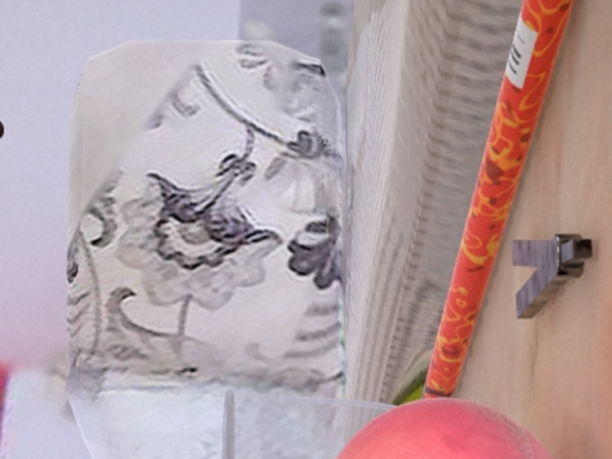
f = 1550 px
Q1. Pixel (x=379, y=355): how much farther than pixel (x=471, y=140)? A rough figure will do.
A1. around 0.4 meters

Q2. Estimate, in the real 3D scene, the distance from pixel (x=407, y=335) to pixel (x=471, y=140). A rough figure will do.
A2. around 0.4 meters

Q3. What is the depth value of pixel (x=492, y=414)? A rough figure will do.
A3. around 0.4 meters

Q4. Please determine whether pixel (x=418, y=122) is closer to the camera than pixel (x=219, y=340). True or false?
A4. true

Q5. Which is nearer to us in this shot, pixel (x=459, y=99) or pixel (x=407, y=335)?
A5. pixel (x=459, y=99)

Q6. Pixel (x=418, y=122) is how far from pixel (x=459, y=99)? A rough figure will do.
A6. around 0.1 meters

